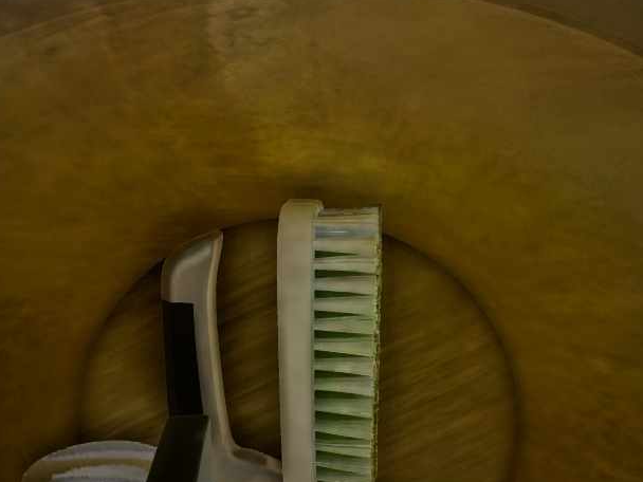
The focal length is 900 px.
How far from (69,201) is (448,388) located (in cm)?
14.5

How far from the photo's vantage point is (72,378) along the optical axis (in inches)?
11.83

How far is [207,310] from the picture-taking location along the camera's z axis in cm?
27.6

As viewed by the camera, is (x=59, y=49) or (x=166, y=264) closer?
(x=59, y=49)

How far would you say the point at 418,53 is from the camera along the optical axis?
191mm

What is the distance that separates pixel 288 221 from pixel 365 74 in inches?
2.50

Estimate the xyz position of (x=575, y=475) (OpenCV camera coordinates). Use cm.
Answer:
(8.5, 7.8, 29.7)

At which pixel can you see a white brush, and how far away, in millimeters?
[335,370], 264 millimeters

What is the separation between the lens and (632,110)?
182mm

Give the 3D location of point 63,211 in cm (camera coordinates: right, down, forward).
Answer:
(-7.0, -0.8, 24.6)

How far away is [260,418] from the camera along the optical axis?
31.0cm

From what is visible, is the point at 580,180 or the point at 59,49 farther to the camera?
the point at 580,180

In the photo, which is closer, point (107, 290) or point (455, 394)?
point (107, 290)

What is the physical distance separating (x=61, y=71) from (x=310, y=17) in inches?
2.00

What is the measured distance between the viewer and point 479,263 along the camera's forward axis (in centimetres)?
28.9

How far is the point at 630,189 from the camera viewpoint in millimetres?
216

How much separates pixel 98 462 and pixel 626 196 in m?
0.190

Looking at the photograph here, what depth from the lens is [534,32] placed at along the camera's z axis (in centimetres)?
16.1
